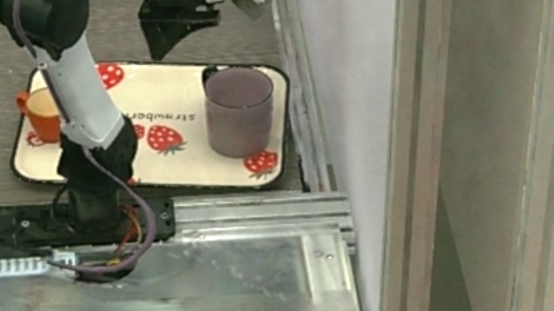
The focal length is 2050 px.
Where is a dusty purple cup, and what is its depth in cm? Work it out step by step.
Location: (235, 89)
Edges: (237, 66), (237, 158)
Apparent size = 158 - 66 = 92 px
Real size ≈ 12.0 cm
Distance = focal length × real size / apparent size = 2050 × 12.0 / 92 = 267.4 cm
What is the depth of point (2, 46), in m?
2.875
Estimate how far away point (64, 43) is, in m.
2.267
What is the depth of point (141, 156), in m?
2.660
